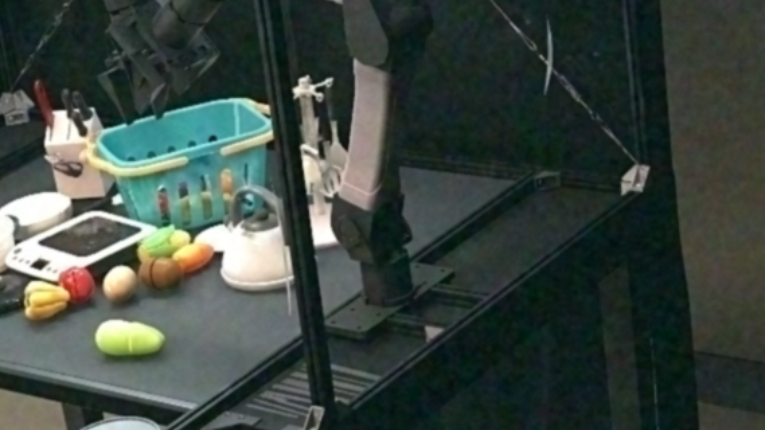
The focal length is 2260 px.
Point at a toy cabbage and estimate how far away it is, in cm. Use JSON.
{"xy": [109, 341], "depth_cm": 283.7}
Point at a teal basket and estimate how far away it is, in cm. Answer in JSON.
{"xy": [136, 178], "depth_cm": 313.4}
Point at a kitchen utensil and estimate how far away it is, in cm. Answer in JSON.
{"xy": [334, 167], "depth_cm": 308.8}
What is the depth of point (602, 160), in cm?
312.2
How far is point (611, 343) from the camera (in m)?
3.17
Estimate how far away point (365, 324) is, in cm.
278.7
